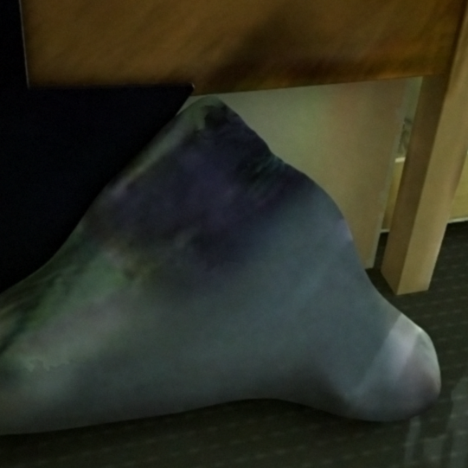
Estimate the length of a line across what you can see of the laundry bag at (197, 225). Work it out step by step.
Real size ~ 36.4 cm
Endpoints: (193, 103), (204, 406)
Size in pixels = sqrt((204 - 193)**2 + (406 - 103)**2) = 303 px
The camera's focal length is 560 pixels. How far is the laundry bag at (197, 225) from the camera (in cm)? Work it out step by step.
Distance from the camera = focal length * real size / size in pixels = 560 * 36.4 / 303 = 67.3 cm
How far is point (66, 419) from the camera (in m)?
0.657
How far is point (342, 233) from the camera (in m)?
0.773
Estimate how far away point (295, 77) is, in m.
0.689
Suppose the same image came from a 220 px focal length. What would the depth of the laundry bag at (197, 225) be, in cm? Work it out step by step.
Distance from the camera = focal length * real size / size in pixels = 220 * 36.4 / 303 = 26.4 cm
